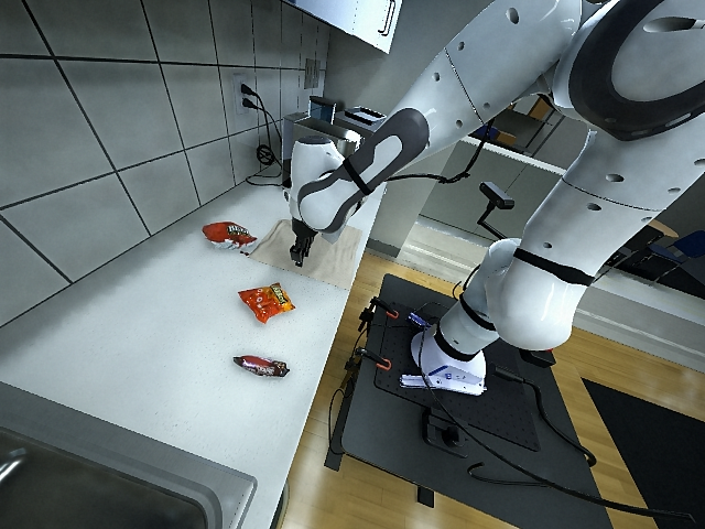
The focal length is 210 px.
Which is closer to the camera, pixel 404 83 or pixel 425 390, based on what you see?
pixel 425 390

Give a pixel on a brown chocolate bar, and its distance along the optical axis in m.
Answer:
(281,368), 0.471 m

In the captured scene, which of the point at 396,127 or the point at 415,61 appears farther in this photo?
the point at 415,61

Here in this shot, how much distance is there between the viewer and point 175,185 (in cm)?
67.3

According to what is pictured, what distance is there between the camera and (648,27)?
0.526 ft

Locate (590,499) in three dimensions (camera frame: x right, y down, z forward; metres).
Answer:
(0.218, 0.215, 0.196)

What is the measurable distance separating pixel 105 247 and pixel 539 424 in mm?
1263

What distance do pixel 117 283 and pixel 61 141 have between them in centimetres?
31.0

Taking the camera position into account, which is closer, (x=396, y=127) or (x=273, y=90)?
(x=396, y=127)

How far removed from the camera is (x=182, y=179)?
0.687 metres

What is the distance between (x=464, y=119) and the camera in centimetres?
28.0

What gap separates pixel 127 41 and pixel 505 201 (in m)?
0.981

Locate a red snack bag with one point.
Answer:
(232, 234)

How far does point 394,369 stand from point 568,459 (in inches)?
19.53

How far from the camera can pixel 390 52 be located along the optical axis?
1276mm

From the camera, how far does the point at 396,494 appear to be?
1.014m

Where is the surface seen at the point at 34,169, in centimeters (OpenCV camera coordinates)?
(-58.5, -17.6, 39.5)

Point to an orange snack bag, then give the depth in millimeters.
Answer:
[268, 301], 551 millimeters

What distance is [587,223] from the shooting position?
27.9cm

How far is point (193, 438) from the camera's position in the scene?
14.96 inches

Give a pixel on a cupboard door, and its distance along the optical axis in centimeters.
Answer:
(365,9), 66.7 centimeters
